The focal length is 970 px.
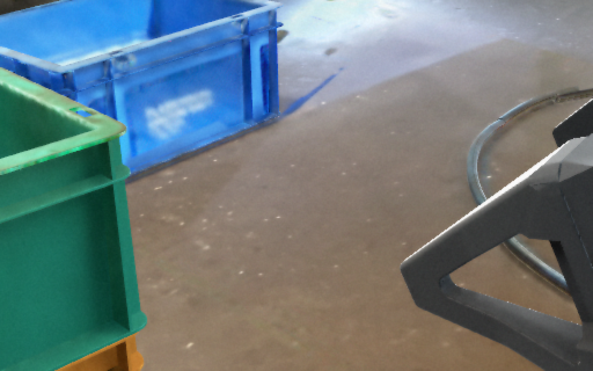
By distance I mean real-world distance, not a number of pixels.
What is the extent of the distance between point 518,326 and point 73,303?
0.440 metres

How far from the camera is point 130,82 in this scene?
1301mm

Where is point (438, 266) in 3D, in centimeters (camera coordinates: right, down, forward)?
(3.9, 2.2, 26.8)

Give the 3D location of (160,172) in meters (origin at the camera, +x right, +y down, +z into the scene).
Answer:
(-0.191, -0.019, 1.354)

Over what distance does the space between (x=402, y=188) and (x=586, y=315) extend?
1.050 metres

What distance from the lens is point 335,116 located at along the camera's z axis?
153.1 centimetres

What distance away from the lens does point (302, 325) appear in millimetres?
990

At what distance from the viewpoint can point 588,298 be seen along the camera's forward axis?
0.719 feet

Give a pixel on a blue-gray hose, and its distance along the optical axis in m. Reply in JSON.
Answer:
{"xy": [482, 139], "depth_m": 1.371}

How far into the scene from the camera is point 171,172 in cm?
135.2

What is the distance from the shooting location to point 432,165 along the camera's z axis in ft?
4.418

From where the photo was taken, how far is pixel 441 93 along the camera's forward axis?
1.614m

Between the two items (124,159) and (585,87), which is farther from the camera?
(585,87)

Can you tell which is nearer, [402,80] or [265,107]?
[265,107]

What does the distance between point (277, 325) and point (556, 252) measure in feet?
2.541

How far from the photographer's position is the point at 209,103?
1.425 meters

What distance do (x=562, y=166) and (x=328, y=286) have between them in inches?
33.56

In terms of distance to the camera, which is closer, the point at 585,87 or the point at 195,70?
the point at 195,70
